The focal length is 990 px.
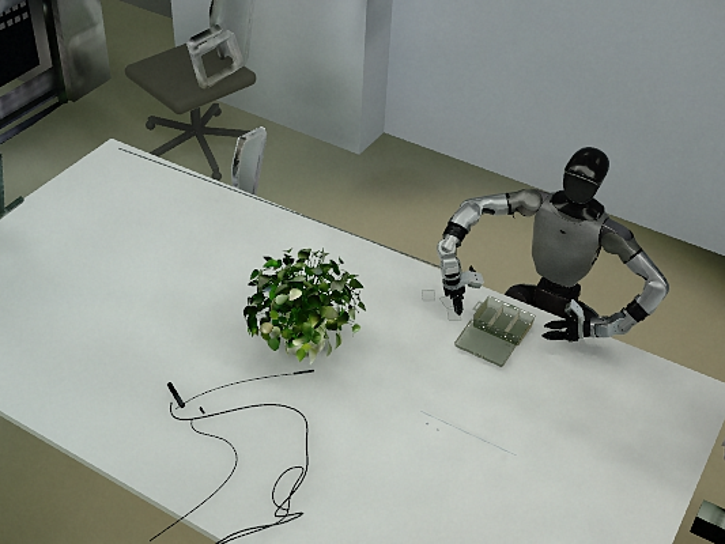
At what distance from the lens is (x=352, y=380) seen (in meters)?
2.885

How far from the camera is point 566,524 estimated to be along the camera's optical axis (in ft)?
8.356

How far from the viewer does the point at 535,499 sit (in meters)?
2.599

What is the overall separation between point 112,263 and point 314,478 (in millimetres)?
1087

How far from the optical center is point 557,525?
2.543 m

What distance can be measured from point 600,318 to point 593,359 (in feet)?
0.480

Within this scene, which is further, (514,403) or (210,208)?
(210,208)

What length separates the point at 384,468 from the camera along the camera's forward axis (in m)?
2.652

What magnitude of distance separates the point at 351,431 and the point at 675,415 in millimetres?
925

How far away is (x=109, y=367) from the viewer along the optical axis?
9.447ft

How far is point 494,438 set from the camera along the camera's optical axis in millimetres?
2746

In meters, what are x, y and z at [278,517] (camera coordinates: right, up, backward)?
(-0.216, -0.628, -2.522)

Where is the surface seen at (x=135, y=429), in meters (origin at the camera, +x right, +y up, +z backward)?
(-0.628, -0.434, -2.714)

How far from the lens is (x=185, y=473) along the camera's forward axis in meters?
2.609

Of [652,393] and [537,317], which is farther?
[537,317]

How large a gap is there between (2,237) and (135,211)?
0.452 meters

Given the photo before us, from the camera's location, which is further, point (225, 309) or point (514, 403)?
point (225, 309)
